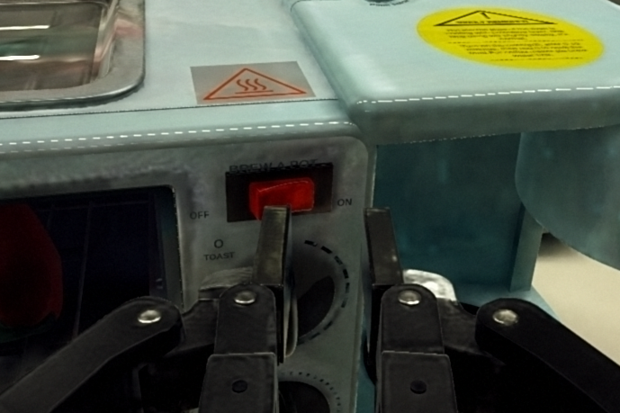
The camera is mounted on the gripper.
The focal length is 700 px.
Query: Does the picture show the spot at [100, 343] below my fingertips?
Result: yep
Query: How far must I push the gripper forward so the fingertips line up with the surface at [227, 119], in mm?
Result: 21 mm
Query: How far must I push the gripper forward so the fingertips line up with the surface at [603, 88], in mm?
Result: 40 mm
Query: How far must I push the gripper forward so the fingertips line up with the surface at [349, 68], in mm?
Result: 47 mm
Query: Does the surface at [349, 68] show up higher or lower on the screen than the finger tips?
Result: higher
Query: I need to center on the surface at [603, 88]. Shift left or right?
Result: right
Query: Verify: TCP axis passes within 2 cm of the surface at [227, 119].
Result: nope
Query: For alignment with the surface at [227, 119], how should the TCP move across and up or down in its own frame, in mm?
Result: 27 mm left and 26 mm up
